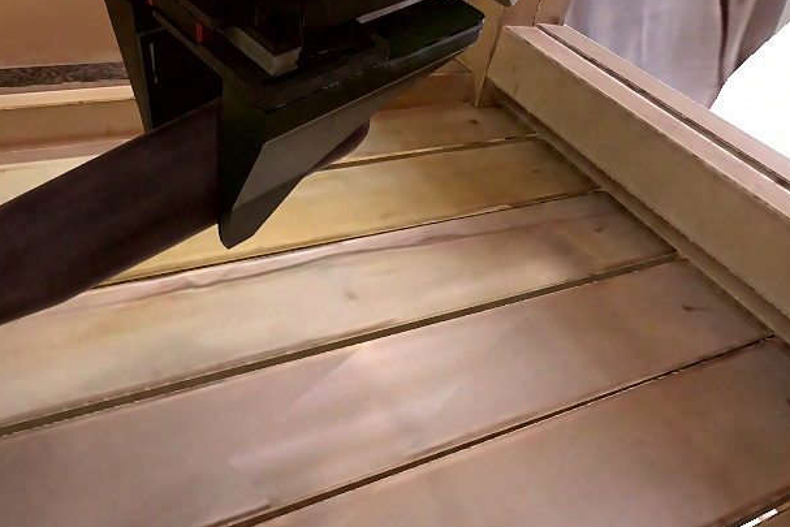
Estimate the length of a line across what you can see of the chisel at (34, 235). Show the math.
Actual size ≈ 3.7 cm
Edge pixels: (15, 197), (67, 300)
Size in the image = sqrt((67 - 15)^2 + (300 - 197)^2) = 115 px
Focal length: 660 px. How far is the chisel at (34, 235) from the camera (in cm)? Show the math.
Distance = focal length * actual size / size in the image = 660 * 3.7 / 115 = 21.2 cm
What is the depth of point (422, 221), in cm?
45.1
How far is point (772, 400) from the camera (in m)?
0.364
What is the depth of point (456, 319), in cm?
38.2
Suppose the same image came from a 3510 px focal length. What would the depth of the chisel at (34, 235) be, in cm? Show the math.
Distance = focal length * actual size / size in the image = 3510 * 3.7 / 115 = 112.9 cm
